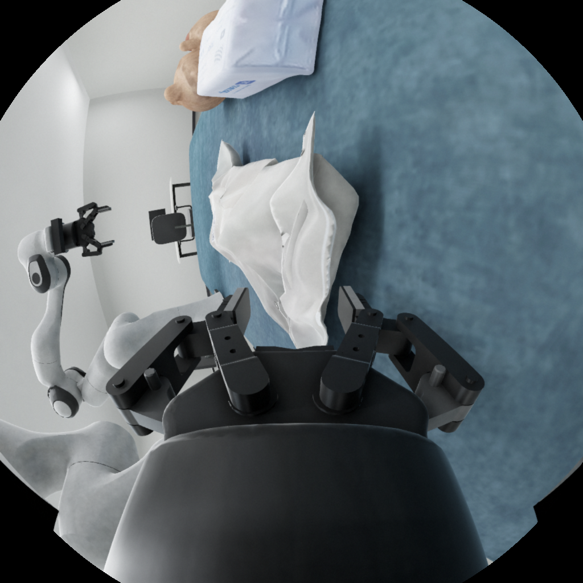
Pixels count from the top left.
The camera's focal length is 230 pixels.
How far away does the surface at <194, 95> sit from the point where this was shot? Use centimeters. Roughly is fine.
29
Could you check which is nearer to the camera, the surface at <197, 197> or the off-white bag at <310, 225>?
off-white bag at <310, 225>
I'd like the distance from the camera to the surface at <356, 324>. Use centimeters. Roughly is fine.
9
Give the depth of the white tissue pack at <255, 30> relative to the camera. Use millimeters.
114
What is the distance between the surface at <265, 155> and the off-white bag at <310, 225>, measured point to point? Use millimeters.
199
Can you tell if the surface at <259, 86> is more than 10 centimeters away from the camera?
yes
